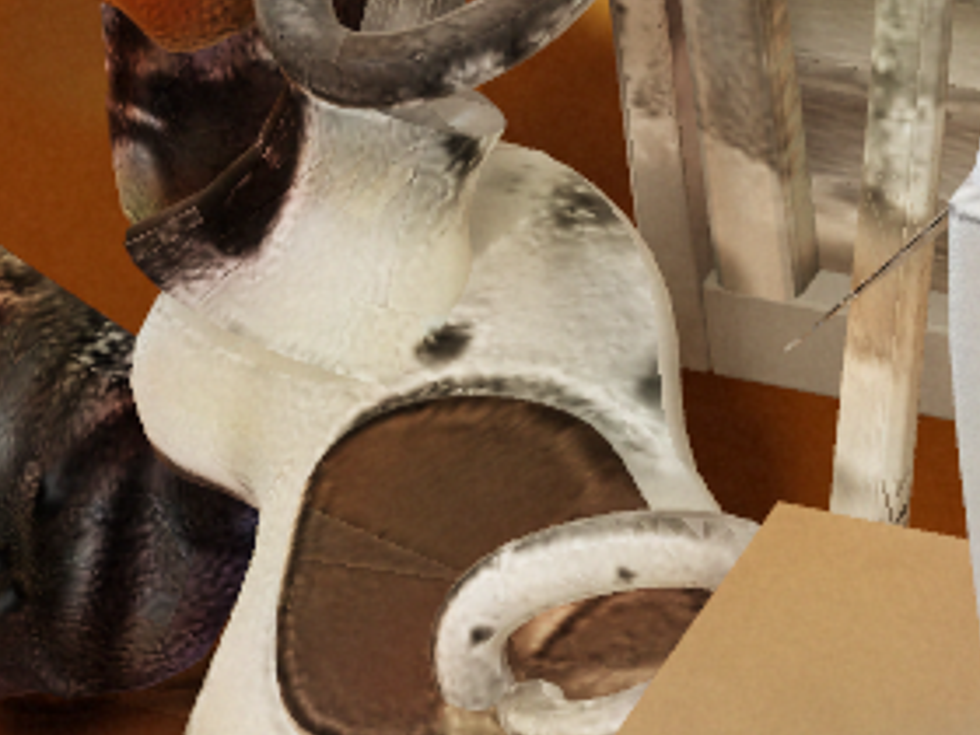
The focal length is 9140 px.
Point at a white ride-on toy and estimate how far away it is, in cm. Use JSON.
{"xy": [425, 341], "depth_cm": 375.5}
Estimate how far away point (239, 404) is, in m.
3.739
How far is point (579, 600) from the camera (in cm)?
360.0
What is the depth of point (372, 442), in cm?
369.6
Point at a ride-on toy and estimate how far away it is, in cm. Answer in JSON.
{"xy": [176, 92], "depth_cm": 391.8}
